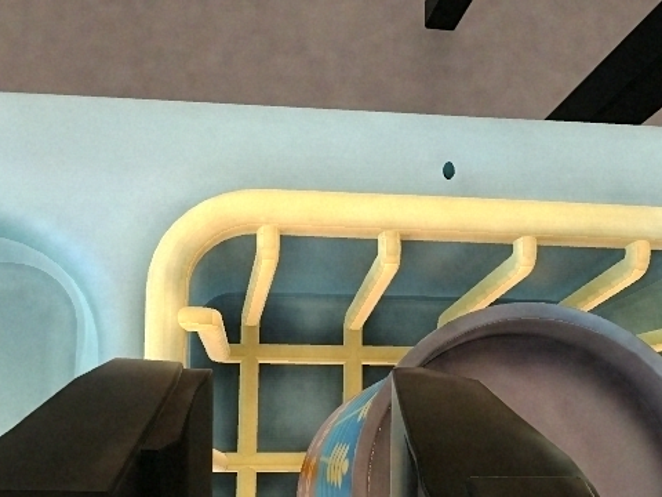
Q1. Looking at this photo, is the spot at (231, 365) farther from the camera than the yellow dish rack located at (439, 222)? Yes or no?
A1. Yes

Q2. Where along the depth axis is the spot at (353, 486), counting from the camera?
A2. 155 mm

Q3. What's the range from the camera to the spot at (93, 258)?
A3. 196 mm

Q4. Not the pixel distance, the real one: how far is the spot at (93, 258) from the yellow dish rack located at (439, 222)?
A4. 71 mm

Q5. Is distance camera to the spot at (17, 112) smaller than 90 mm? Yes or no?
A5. No

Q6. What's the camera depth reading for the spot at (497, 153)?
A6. 217 mm

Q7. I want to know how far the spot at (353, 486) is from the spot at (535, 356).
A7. 44 mm

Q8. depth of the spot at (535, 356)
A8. 176 mm

